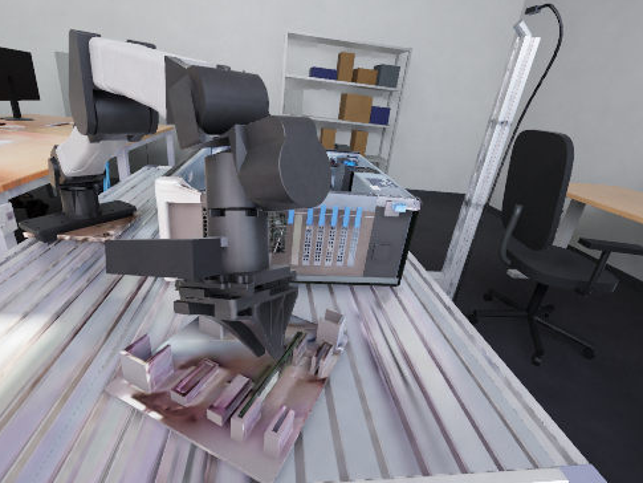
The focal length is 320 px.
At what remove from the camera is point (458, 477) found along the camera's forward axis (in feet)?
1.032

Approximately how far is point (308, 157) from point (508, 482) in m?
0.356

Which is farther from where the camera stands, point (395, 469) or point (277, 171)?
point (395, 469)

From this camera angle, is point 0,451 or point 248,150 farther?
point 0,451

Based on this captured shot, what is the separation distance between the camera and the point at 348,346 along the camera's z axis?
46.9cm

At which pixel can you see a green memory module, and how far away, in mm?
(285, 360), 388 mm

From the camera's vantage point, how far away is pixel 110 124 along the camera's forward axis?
420 millimetres

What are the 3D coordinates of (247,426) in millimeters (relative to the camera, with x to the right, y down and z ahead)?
(-72, 178, 312)

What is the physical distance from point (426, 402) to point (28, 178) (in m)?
1.500

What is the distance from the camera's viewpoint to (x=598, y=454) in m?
1.276

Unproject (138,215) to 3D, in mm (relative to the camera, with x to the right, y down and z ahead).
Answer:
(-429, -61, 753)

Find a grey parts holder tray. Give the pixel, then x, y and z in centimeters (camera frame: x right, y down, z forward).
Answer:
(179,389), at (-15.1, 15.7, 34.4)

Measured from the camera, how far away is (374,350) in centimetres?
46.9

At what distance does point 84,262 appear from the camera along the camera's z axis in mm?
584

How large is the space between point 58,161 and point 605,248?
1.893 metres

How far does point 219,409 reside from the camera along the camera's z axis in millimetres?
327

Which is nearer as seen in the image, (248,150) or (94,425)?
(248,150)

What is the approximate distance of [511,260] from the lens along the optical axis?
1795 mm

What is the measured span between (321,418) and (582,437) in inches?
61.48
